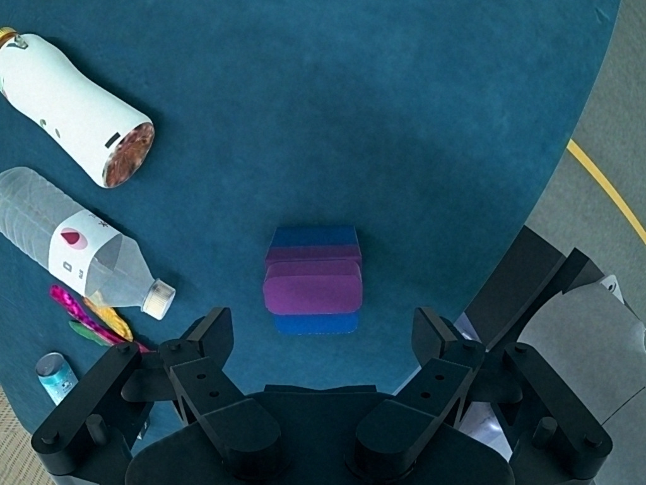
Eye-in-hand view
(1) How far away does the clear plastic bottle seen at column 36, row 233 sit from the point where this was shot (millimetres)? Format: JSON
Solution: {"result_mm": 199}
(2) Say which is more distant from the camera: the colourful feather shuttlecock seen at column 65, row 300 or the purple block seen at column 332, row 297. Format: JSON
Solution: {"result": "colourful feather shuttlecock"}
(3) Need depth of the blue block seen at column 287, row 233 from the camera. (in millimetres) Format: JSON
Solution: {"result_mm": 248}
(4) Where along the depth axis is the point at column 69, row 148, counting from the camera (millimetres)? Format: JSON
Solution: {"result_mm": 174}
(5) How far is the white bottle seen at column 39, row 86 from where the picture was taken (millimetres)? Format: JSON
Solution: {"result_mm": 152}
(6) Between the point at column 485, row 107 and the point at column 139, row 229, which is nearer the lens? Format: JSON
Solution: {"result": "point at column 485, row 107"}
